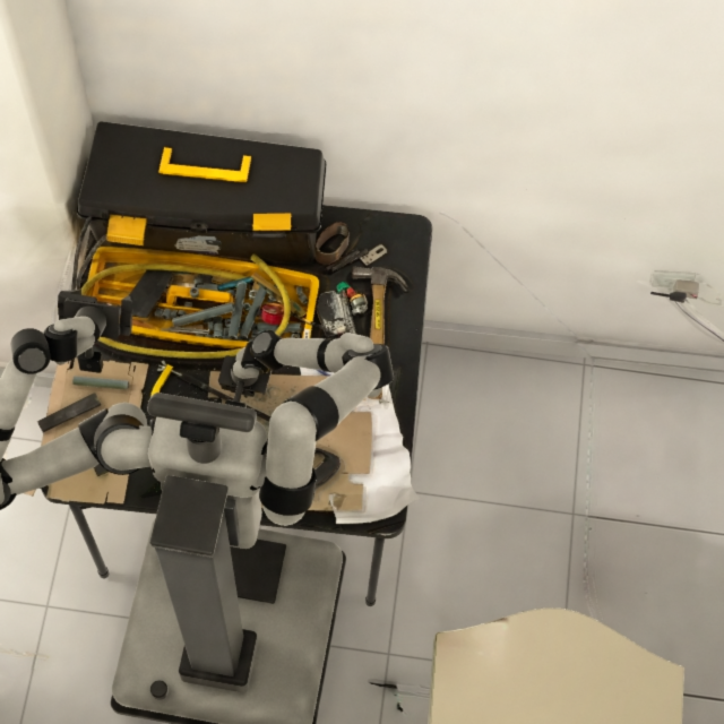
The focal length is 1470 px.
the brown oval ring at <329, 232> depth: 3.33 m.
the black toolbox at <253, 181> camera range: 3.12 m.
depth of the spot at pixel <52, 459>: 2.68 m.
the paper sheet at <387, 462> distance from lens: 3.12 m.
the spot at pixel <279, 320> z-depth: 3.21 m.
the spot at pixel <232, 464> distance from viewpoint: 2.55 m.
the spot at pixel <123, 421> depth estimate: 2.60 m.
